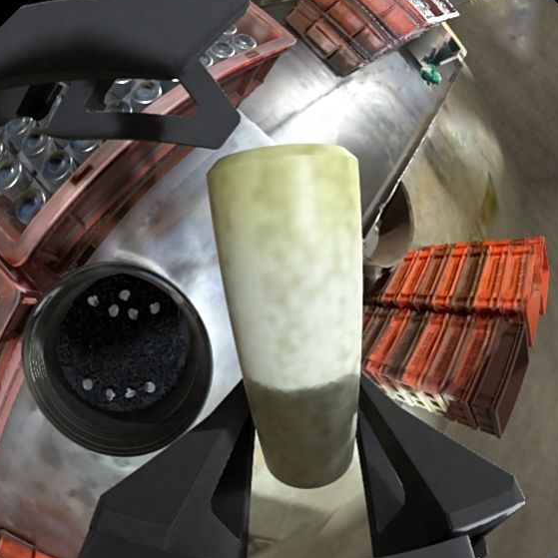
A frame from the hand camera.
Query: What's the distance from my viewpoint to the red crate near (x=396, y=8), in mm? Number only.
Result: 448
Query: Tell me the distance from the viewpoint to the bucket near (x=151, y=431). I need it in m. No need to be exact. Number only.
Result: 0.29
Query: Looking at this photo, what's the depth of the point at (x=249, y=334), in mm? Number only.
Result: 69
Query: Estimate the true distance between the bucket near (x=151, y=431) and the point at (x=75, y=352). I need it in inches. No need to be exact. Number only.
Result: 6
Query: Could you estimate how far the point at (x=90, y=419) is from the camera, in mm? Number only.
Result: 272
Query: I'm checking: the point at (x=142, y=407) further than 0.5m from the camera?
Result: no
